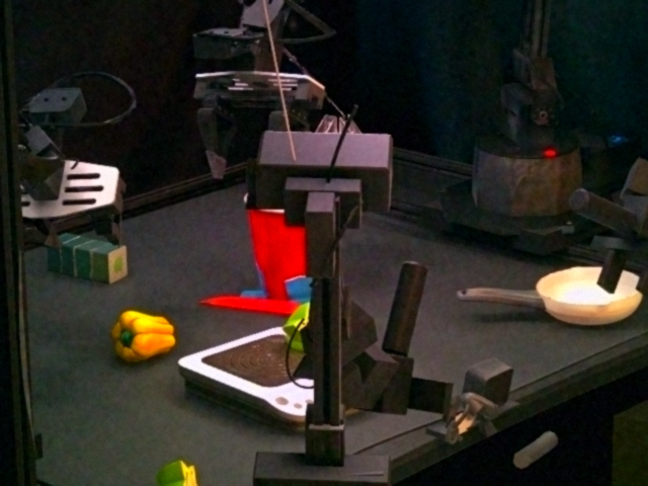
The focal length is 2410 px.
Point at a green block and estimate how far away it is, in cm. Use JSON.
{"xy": [83, 268], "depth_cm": 276.8}
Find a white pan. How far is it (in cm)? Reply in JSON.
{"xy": [587, 303], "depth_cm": 266.7}
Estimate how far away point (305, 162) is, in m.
1.761
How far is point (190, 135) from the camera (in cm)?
307.8
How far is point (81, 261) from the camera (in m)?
2.767
